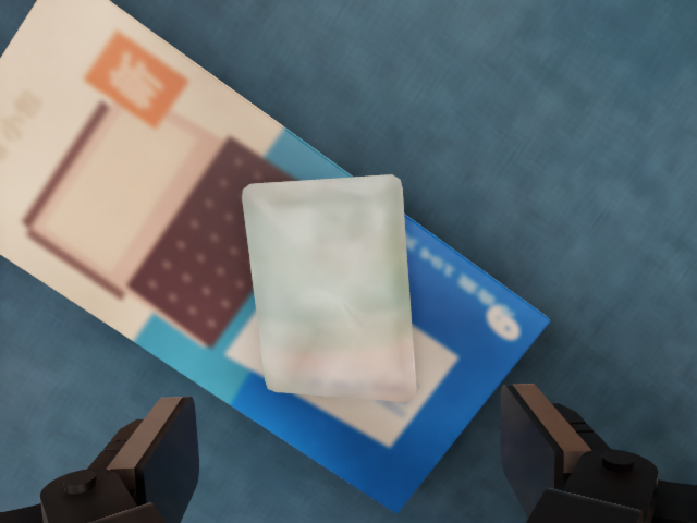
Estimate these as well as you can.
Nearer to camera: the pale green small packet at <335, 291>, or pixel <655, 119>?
The pale green small packet at <335, 291>
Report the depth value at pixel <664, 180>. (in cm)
27.5 cm
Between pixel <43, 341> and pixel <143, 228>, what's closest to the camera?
Pixel <143, 228>
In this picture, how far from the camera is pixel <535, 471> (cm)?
12.3 cm
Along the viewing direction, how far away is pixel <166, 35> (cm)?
26.0 cm
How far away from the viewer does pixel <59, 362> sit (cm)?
28.0 cm
